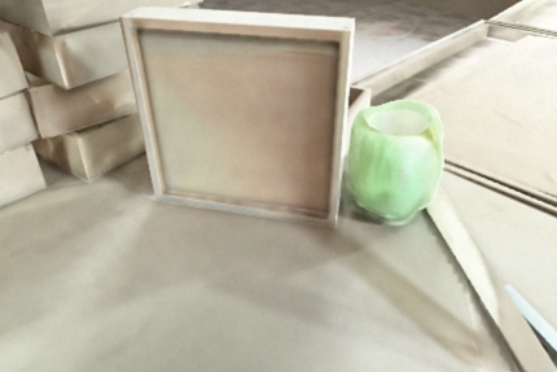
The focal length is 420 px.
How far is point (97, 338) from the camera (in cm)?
32.9
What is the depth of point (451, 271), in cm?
38.6
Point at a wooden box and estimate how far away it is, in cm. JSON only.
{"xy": [228, 95], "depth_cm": 39.8}
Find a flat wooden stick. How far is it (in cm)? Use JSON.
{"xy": [463, 241], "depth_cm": 40.6}
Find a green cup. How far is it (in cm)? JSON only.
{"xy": [397, 152], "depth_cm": 39.2}
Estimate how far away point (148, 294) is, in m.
0.364
